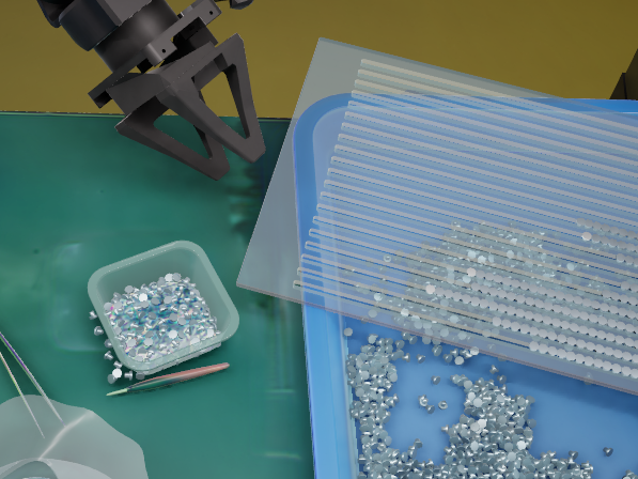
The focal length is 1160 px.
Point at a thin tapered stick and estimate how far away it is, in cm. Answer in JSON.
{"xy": [176, 376], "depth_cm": 73.9}
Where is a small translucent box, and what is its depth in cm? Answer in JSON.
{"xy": [186, 261], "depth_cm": 77.4}
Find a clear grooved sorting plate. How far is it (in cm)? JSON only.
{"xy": [363, 76], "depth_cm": 85.4}
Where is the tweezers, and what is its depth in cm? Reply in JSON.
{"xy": [31, 376], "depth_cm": 73.0}
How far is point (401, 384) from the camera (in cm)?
75.3
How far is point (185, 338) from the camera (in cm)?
75.0
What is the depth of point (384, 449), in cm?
72.2
